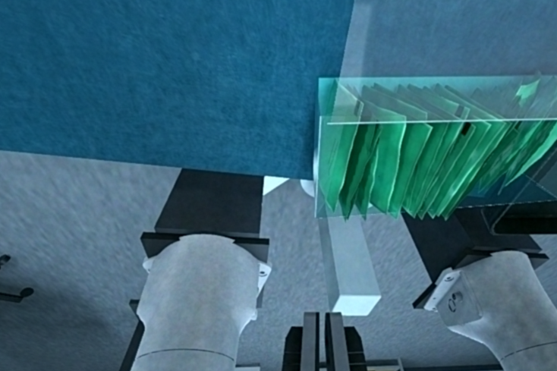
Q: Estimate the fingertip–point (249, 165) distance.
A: The fingertips are 22.0 centimeters from point (249, 165).
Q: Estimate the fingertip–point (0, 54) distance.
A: The fingertips are 31.6 centimeters from point (0, 54).
